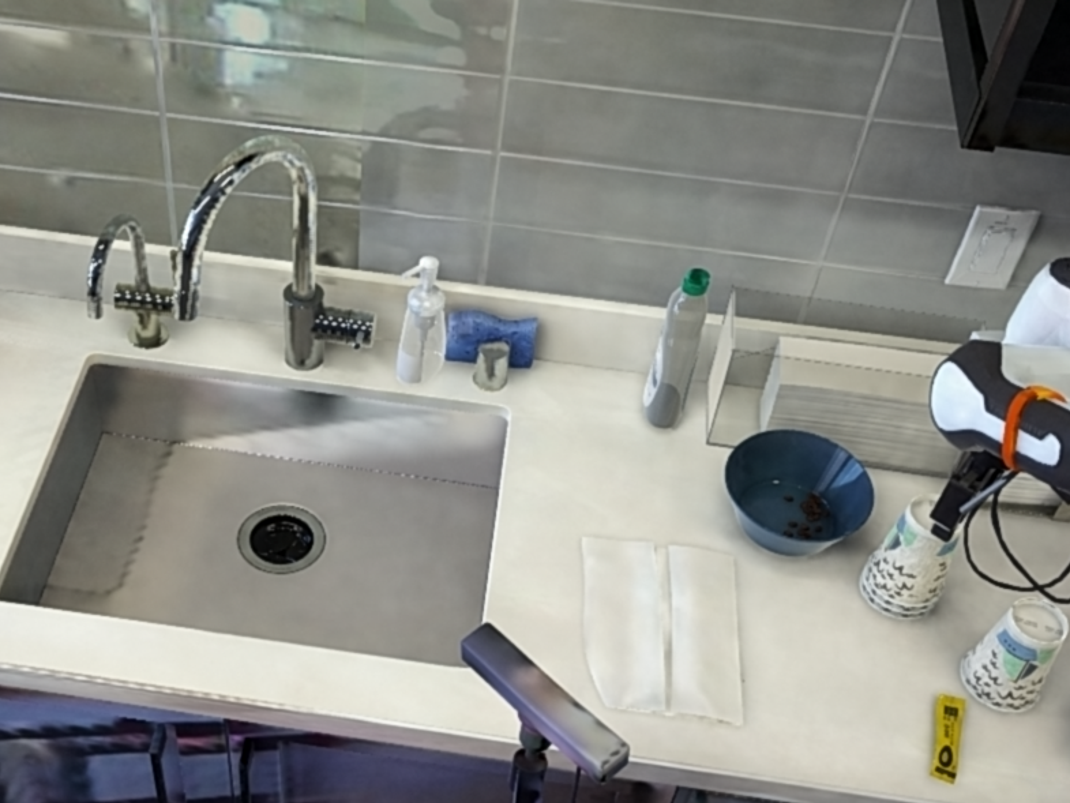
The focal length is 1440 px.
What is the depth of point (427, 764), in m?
1.664
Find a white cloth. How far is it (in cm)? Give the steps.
Location: (676, 660)
Edge pixels: (583, 634), (737, 629)
Apparent size = √((737 - 583)² + (634 - 629)²) = 154 px
Real size ≈ 17.6 cm
Depth = focal length · real size / apparent size = 1440 · 17.6 / 154 = 164.6 cm
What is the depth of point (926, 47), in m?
1.519
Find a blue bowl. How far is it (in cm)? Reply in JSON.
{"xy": [761, 480], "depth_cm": 178.6}
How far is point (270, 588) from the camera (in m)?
1.872
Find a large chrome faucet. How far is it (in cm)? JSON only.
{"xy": [192, 225], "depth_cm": 155.5}
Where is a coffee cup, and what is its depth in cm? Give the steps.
Location: (1017, 637)
Edge pixels: (980, 700), (1063, 613)
Apparent size = √((1063 - 980)² + (700 - 613)²) = 120 px
Real size ≈ 13.2 cm
Depth = focal length · real size / apparent size = 1440 · 13.2 / 120 = 158.4 cm
